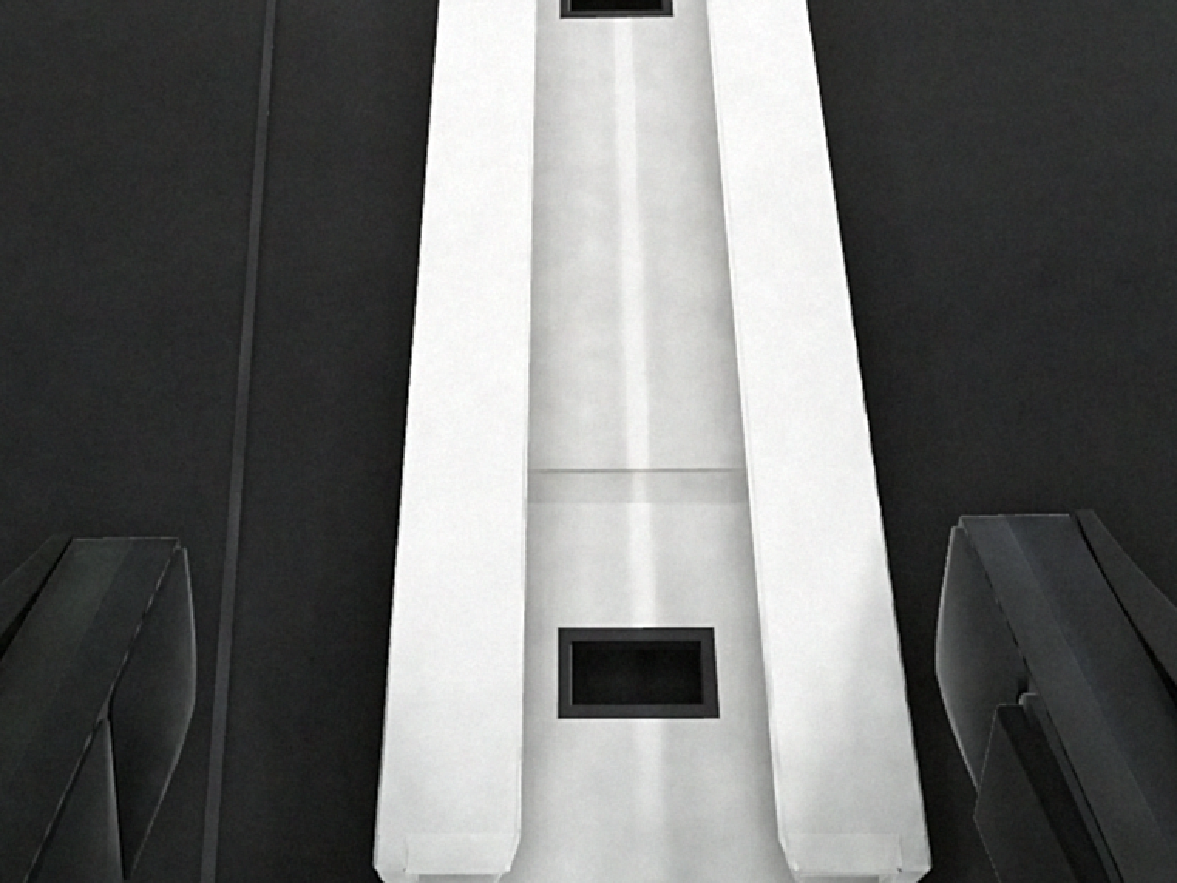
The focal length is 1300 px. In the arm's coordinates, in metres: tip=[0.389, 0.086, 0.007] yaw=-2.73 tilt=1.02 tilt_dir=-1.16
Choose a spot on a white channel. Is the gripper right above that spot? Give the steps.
White channel: at (647, 446)
Where the gripper would land: (574, 674)
Gap right in the image ≈ 0.008 m
Gap up in the image ≈ 0.027 m
Image right, in the arm's axes = (cos(yaw), sin(yaw)) = (cos(-2.73), sin(-2.73)) = (-0.916, -0.400)
Image up, in the arm's axes = (-sin(yaw), cos(yaw)) = (0.400, -0.916)
Move = gap right × image right + gap up × image up = 0.008 × (-0.916, -0.400) + 0.027 × (0.400, -0.916) = (0.003, -0.028) m
Goal = tip + move = (0.389, 0.086) + (0.003, -0.028) = (0.392, 0.058) m
Length of the move = √(0.003² + (-0.028)²) = 0.028 m
Lined up (within 0.02 m)? 0.028 ≥ 0.02, so no
